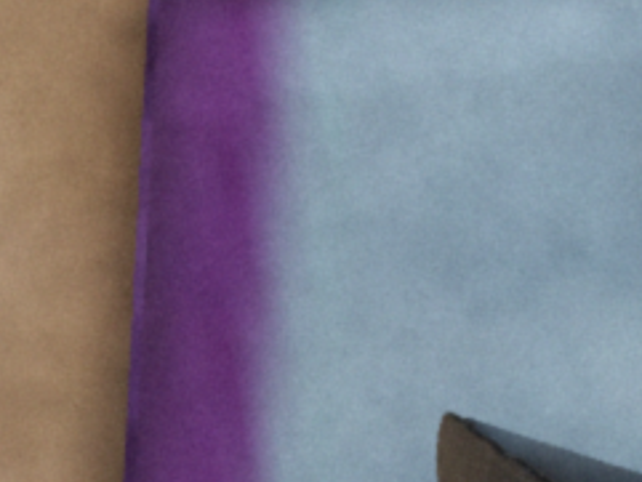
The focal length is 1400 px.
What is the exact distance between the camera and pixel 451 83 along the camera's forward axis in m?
0.161

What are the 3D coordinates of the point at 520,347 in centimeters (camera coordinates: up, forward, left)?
(-1.2, 15.8, -2.2)

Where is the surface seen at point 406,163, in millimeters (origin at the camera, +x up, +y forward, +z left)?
(9, 159, -9)

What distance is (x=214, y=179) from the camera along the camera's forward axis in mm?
156

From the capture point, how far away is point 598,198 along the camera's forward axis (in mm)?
161

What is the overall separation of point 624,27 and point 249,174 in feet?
0.153

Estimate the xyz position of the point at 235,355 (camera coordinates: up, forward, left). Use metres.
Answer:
(-0.012, 0.153, 0.009)

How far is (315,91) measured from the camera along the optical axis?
0.521ft

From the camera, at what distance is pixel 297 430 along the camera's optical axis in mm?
153

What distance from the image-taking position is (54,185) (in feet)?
0.520

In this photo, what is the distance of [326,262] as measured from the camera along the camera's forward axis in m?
0.156

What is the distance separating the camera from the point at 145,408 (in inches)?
5.96

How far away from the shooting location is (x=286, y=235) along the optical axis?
0.512 feet
